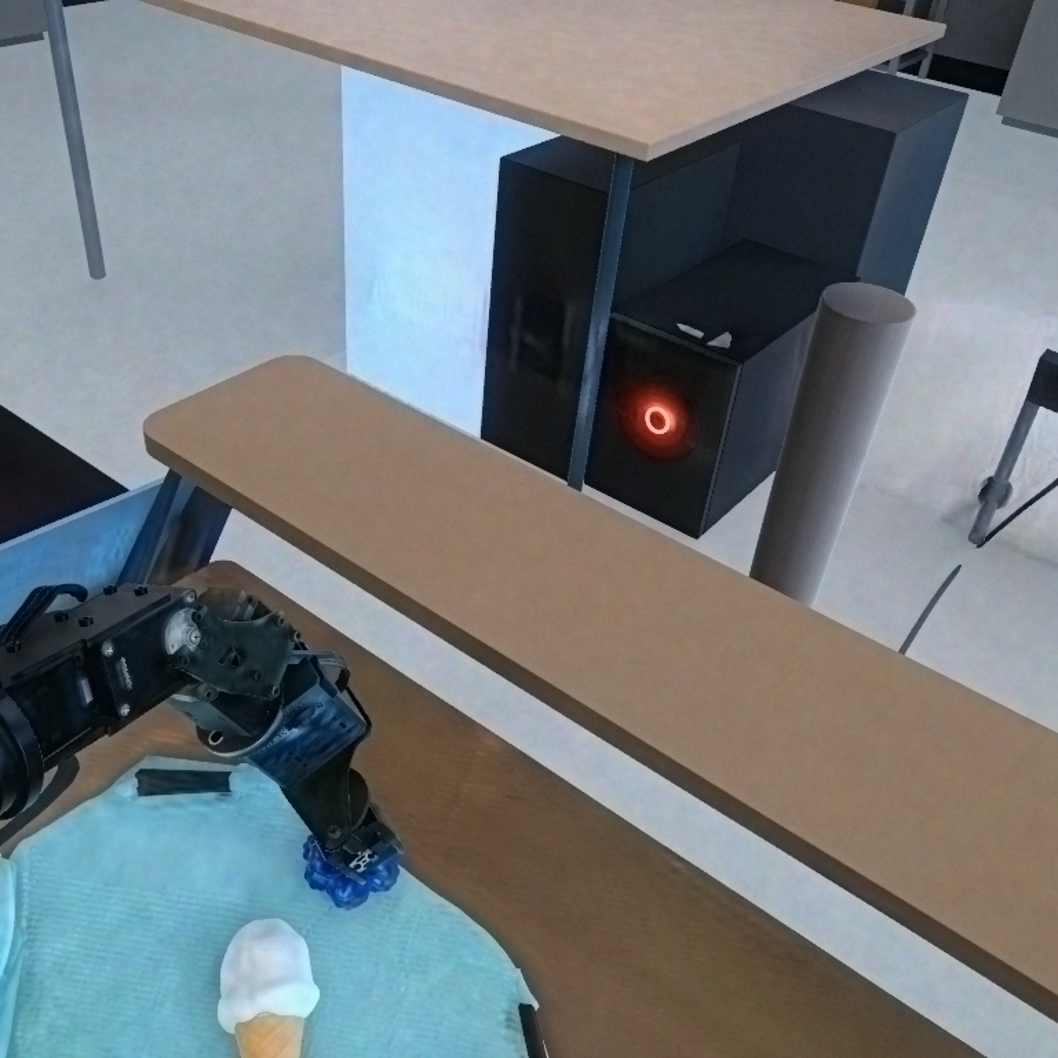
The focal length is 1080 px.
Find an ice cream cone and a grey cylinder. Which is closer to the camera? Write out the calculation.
Ice cream cone: at (261, 1024), depth ≈ 44.3 cm
Grey cylinder: at (874, 340), depth ≈ 136.3 cm
Compare the depths: 44.3 < 136.3
Closer: ice cream cone
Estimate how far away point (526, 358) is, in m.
1.998
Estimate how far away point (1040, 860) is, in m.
0.418
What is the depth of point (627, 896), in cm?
54.0
